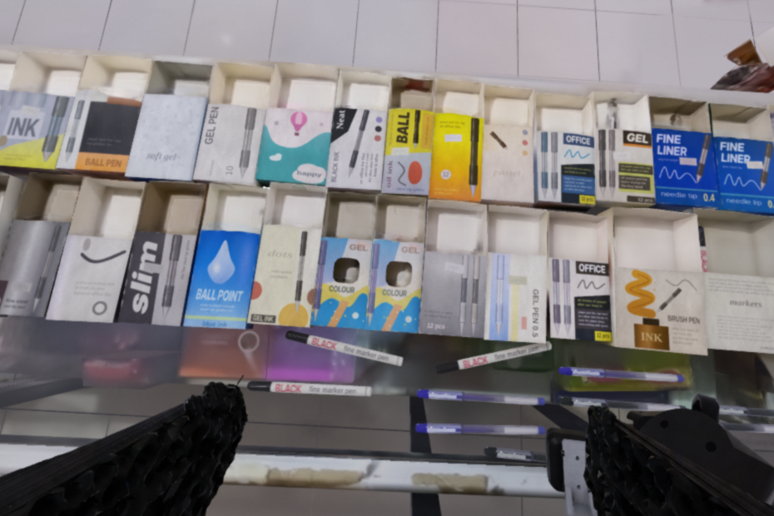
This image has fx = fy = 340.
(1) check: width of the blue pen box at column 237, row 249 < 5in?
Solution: Yes.
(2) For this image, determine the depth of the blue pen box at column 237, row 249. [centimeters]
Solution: 38.1
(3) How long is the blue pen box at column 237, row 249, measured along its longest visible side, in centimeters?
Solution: 16.8
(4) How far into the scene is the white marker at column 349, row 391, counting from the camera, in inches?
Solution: 14.4
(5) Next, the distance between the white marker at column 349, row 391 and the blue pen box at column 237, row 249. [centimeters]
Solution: 20.0
